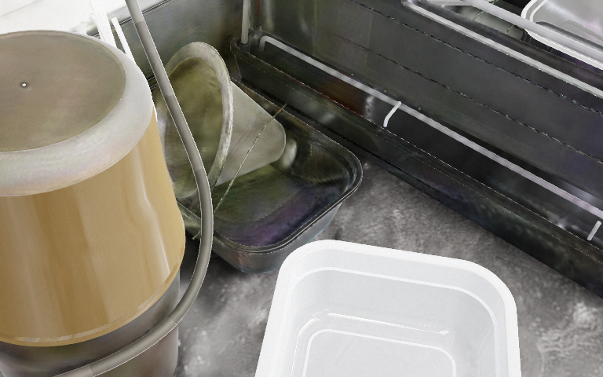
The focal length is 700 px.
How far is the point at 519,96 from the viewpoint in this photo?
0.445 m

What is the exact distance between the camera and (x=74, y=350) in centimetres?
32.0

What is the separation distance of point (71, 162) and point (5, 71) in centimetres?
5.9

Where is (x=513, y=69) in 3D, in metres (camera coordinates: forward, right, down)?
(0.437, 0.132, -0.074)

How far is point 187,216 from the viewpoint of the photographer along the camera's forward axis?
45.5 cm

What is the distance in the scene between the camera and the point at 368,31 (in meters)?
0.494

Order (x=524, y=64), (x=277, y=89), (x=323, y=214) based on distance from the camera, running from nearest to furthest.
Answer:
(x=524, y=64) < (x=323, y=214) < (x=277, y=89)

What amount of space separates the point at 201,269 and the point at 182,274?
0.127 metres

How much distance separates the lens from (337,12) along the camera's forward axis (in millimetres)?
502

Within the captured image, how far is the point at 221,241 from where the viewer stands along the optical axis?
17.33 inches

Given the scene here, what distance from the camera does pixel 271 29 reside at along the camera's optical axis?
556 millimetres

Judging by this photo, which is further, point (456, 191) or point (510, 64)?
point (456, 191)

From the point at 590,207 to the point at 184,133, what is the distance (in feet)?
0.846

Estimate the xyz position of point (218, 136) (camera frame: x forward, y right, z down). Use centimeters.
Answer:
(53.9, -6.4, -4.0)

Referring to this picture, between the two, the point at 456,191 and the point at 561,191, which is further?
the point at 456,191

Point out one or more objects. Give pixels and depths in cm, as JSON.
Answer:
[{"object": "cord", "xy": [200, 272], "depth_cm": 35.4}]

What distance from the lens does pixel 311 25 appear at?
526 mm

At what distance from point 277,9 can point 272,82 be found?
0.067 m
